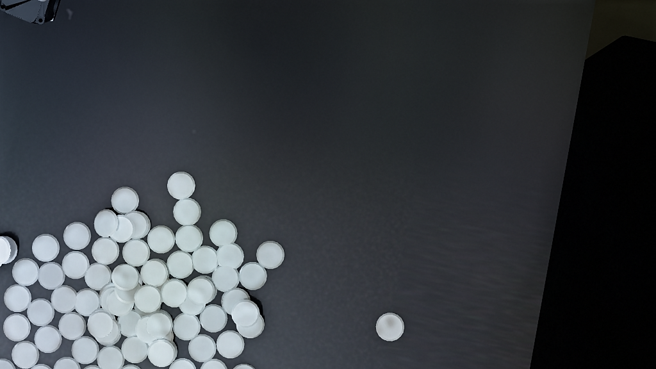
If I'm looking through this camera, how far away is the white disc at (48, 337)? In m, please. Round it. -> About 1.3m.
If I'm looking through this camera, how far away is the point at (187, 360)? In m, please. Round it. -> About 1.3m.
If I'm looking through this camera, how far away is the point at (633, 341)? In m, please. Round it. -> About 1.7m.
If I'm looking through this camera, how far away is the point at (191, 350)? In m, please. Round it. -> About 1.3m.
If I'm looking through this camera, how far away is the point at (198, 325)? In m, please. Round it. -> About 1.3m.
